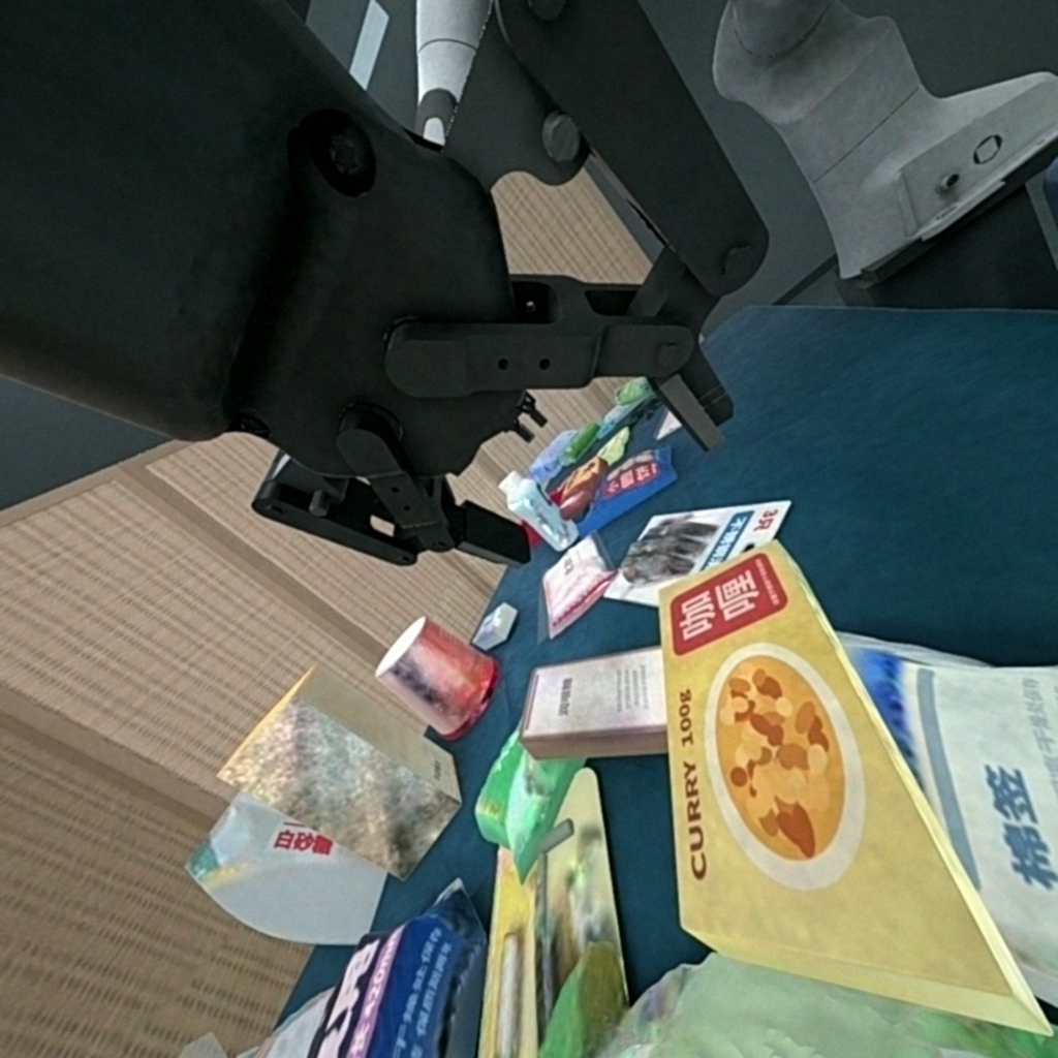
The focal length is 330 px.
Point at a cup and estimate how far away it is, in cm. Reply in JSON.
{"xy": [441, 680], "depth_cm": 40.1}
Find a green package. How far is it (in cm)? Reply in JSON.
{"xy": [501, 805], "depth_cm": 24.2}
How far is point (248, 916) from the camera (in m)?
0.279
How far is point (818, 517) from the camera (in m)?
0.257
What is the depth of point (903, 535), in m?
0.203
